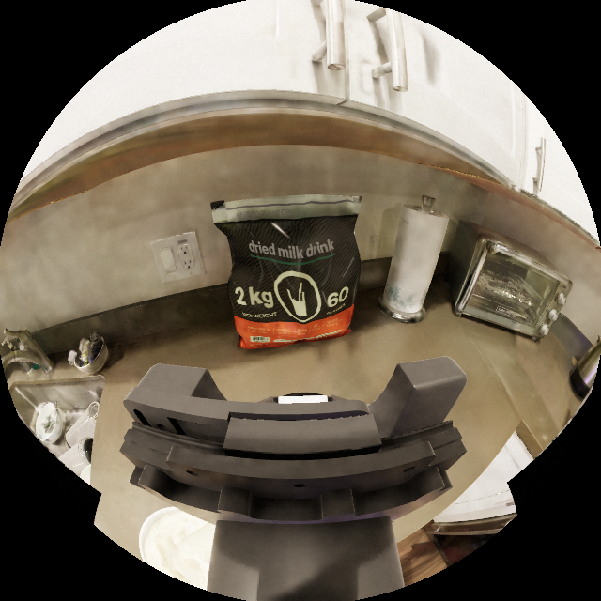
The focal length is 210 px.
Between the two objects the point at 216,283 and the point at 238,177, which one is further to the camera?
the point at 216,283

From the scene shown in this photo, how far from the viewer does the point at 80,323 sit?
0.386 m

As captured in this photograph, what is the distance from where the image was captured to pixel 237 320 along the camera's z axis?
43.6 centimetres

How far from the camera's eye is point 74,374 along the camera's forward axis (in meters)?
0.338

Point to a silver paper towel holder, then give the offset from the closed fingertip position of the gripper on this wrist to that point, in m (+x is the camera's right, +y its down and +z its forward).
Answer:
(403, 315), offset (0.292, -0.033, 0.399)

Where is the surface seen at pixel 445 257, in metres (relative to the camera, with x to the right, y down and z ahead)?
(0.627, -0.185, 0.747)

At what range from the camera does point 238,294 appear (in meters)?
0.387

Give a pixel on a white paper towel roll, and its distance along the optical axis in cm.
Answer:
[407,289], 50.8 cm

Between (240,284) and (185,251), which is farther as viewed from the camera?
(185,251)

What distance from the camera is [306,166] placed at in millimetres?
423

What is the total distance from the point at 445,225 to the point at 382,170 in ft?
0.762

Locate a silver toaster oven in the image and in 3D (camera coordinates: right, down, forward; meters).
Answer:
[492,272], at (0.556, -0.080, 0.426)

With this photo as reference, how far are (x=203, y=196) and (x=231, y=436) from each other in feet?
1.578

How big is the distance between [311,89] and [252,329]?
411mm

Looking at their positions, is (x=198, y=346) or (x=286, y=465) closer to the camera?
(x=286, y=465)

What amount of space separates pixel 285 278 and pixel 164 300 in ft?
1.117

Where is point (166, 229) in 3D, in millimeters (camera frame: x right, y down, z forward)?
(-307, -163, 396)

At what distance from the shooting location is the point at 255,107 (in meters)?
0.113

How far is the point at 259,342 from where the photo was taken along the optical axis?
18.09 inches

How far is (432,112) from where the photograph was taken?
0.127 metres
